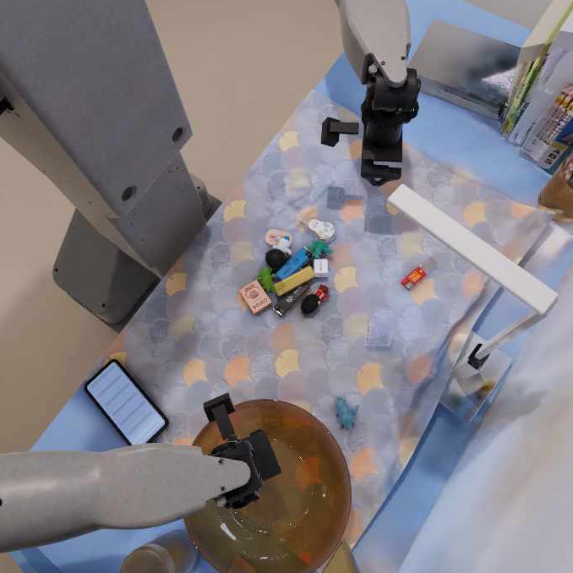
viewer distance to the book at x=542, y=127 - 101 cm
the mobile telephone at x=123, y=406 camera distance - 100 cm
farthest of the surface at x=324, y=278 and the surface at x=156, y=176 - The surface at x=324, y=278
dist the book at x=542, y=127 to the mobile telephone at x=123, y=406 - 92 cm
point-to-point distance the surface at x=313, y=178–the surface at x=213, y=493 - 67 cm
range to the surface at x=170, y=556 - 78 cm
